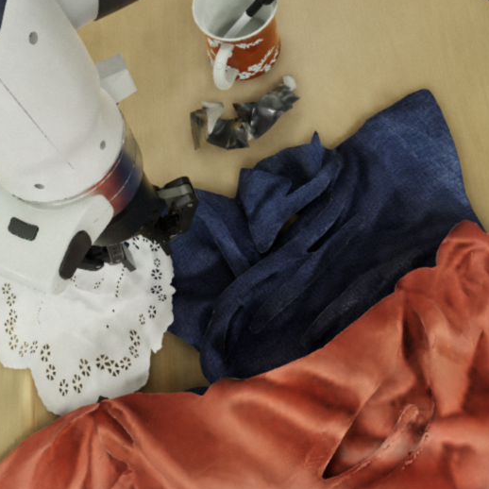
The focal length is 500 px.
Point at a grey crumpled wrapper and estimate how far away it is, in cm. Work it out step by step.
Position in the image: (213, 132)
Edges: (191, 134), (294, 102)
Size in pixels = √((294 - 191)² + (134 - 102)²) = 108 px
True size ≈ 12.0 cm
Distance from the camera = focal length × true size / size in pixels = 500 × 12.0 / 108 = 55.6 cm
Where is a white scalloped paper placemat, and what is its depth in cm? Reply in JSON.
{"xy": [81, 333], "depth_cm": 54.6}
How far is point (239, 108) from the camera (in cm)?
57.4
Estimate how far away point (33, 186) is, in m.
0.29
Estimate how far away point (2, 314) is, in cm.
58.1
